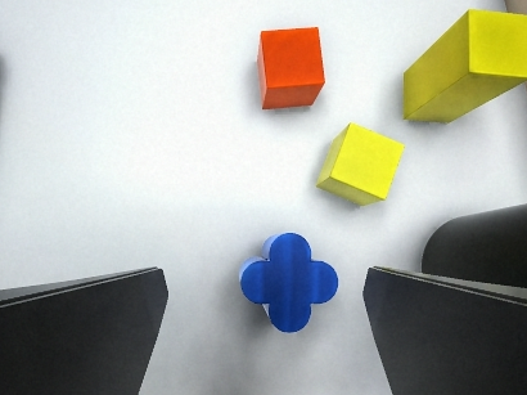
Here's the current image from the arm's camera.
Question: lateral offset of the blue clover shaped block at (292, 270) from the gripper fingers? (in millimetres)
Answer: 11 mm right.

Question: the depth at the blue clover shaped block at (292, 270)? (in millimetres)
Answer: About 158 mm.

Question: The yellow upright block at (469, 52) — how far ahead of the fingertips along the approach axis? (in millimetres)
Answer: About 92 mm.

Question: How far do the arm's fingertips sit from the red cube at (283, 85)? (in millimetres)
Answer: About 108 mm.

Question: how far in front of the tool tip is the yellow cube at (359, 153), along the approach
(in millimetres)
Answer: About 87 mm.

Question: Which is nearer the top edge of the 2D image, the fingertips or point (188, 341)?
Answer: The fingertips.

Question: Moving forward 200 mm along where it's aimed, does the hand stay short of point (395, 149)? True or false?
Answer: False.

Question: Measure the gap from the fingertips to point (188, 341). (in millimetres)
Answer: About 109 mm.

